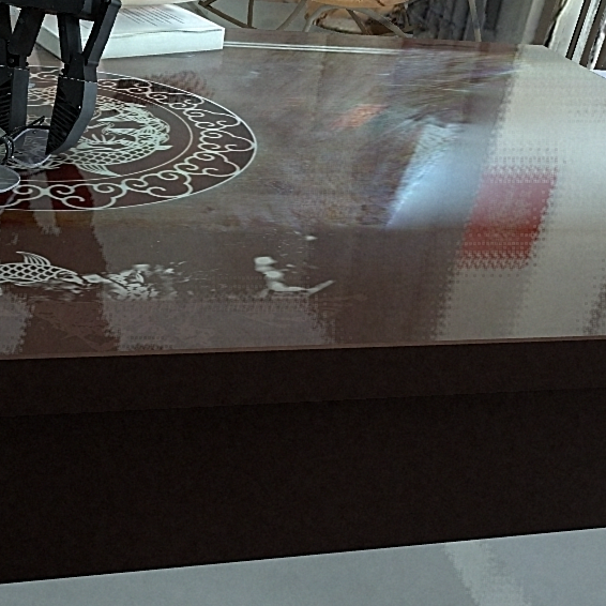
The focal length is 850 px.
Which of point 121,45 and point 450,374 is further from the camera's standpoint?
point 121,45

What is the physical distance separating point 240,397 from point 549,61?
2.898 ft

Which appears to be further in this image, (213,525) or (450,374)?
(213,525)

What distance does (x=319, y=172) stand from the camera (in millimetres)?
728

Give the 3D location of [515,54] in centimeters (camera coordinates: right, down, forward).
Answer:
(29.0, -34.3, 121.6)

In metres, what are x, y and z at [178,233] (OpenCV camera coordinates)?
(-0.088, -0.048, 0.589)

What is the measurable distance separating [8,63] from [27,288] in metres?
0.242

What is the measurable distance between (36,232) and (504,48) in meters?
0.876

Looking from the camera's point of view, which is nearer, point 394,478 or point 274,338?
point 274,338

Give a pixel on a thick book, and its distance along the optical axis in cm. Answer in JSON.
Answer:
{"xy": [133, 20], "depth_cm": 98.3}

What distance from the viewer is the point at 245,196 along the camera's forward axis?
0.662m

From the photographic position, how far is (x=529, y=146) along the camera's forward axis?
0.872 m

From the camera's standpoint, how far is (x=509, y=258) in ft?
2.092

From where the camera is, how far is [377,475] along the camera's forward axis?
61.5 centimetres

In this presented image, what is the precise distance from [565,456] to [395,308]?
21.4 cm

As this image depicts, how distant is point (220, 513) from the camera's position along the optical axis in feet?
1.934

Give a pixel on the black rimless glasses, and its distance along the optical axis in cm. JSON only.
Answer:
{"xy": [29, 139], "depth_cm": 66.6}

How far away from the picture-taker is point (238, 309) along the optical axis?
0.514m

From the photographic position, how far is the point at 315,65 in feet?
3.350
